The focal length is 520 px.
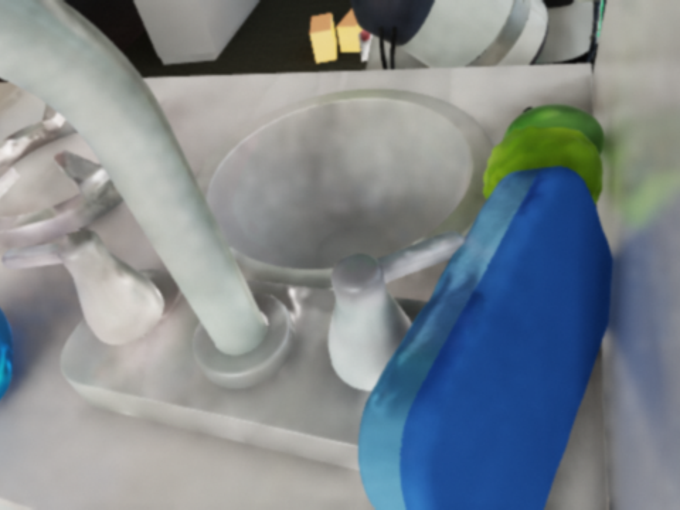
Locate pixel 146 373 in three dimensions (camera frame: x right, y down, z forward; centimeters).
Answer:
(-7.2, 4.4, 19.0)

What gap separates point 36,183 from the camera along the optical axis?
328 millimetres

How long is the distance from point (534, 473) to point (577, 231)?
7.3 centimetres

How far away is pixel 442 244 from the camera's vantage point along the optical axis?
14.9 cm

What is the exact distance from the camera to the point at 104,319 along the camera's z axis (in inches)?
7.25

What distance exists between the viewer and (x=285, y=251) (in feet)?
1.062

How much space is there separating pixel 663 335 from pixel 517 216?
46mm

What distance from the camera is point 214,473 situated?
0.177 metres

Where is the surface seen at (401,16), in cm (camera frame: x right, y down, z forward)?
(4.6, -17.9, 39.3)

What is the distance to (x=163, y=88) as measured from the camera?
15.41 inches

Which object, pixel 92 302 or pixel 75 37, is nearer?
pixel 75 37

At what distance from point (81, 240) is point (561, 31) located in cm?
87.5

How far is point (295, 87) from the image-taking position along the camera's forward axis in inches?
14.02

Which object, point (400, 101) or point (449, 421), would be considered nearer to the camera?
point (449, 421)

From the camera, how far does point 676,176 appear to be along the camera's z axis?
120 millimetres

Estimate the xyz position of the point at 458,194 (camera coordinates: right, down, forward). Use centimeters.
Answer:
(6.5, -3.3, 29.2)

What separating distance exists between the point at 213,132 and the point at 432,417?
0.269 m

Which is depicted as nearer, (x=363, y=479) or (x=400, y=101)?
(x=363, y=479)

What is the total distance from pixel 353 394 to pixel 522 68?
9.56 inches

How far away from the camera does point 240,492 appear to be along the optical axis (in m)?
0.171

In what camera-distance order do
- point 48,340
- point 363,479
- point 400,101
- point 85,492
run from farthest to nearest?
1. point 400,101
2. point 48,340
3. point 85,492
4. point 363,479

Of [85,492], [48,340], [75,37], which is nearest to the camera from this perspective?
[75,37]

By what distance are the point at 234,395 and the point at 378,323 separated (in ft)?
0.204
